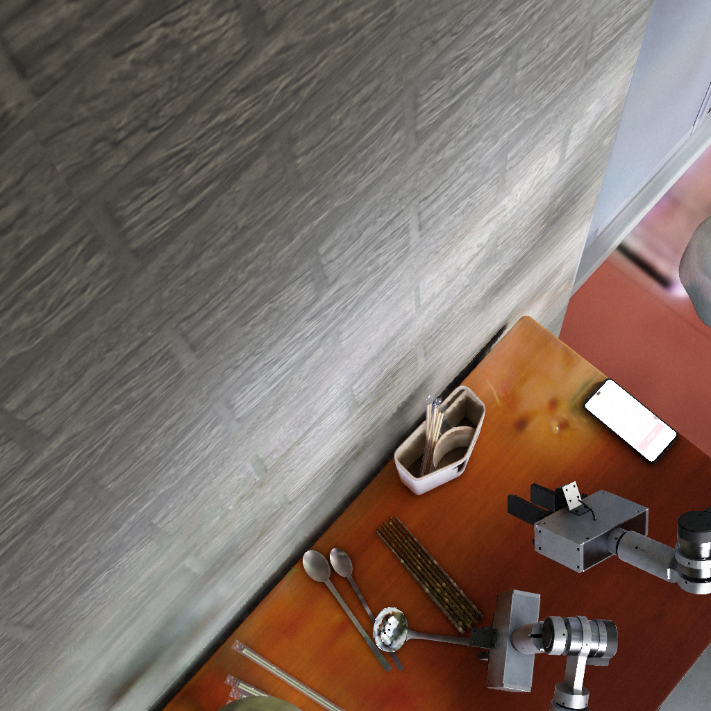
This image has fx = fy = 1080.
Question: From where this photo was taken, how far away is the spot at (262, 145)? Round it.
Answer: approx. 0.9 metres

Question: From where this photo was taken, how far away is the white cutlery holder at (456, 449)? Round it.
Answer: approx. 1.9 metres

Question: From where this photo was taken, how far away is the wrapped chopsticks at (327, 705)? Round it.
Answer: approx. 1.8 metres

Question: From where this photo was taken, how far away is the spot at (656, 277)? Round it.
Answer: approx. 2.8 metres

